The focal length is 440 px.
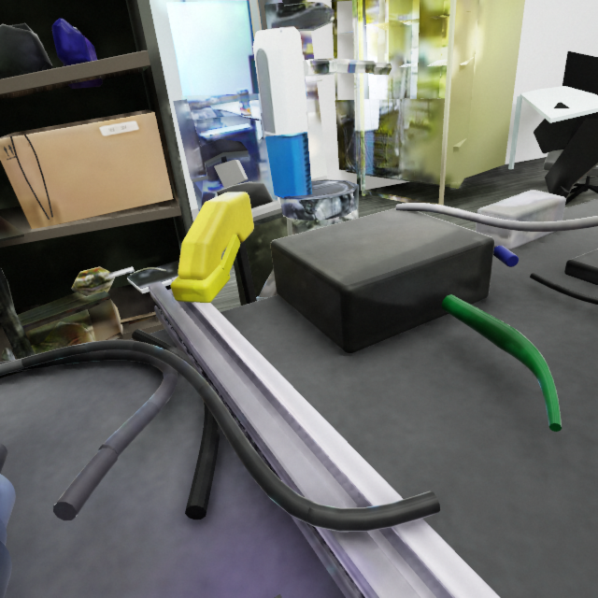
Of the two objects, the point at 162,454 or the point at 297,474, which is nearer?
the point at 297,474

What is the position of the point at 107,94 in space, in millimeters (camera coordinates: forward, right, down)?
(1529, -657, -702)

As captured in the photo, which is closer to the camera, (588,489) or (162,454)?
(588,489)

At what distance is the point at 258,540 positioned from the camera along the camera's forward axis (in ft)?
0.514

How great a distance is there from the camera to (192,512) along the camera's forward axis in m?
0.163

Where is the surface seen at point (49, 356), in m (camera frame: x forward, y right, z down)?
(0.257, -0.144, 0.033)

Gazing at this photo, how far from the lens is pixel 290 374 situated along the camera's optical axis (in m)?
0.240

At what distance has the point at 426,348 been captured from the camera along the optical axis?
249 millimetres

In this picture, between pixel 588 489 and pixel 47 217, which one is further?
pixel 47 217

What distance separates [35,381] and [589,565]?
10.73 inches

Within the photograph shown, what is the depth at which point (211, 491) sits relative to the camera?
177 mm

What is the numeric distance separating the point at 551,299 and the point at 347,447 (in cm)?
19.9

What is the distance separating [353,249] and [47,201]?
124.1 centimetres

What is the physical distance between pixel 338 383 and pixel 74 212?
1279 mm

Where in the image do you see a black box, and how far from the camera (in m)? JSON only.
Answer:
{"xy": [327, 280], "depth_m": 0.244}

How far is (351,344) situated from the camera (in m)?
0.246

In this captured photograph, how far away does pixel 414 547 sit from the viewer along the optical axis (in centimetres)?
12.3

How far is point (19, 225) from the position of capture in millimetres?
1307
